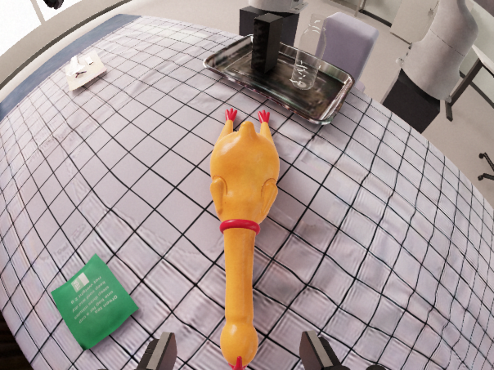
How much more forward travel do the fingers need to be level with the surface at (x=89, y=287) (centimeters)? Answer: Around 8.7 centimeters
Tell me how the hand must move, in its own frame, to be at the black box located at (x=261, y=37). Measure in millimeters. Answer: 43 millimeters to the right, 342 millimeters up and 203 millimeters forward
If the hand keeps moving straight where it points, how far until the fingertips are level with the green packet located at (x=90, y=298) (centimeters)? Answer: Around 8.1 centimeters
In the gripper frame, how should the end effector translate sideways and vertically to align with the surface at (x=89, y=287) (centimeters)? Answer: 17.1 centimeters to the left and 1.9 centimeters down
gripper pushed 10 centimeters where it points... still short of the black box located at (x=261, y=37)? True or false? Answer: True
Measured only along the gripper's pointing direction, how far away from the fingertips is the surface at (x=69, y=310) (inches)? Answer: Around 2.8 inches
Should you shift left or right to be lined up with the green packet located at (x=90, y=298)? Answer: Left
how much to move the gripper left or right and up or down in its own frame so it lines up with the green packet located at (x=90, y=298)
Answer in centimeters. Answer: 16.8 centimeters to the left and 2.9 centimeters down
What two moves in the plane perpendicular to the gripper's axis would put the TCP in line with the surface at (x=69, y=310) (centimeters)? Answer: 20.1 centimeters to the left and 4.9 centimeters down
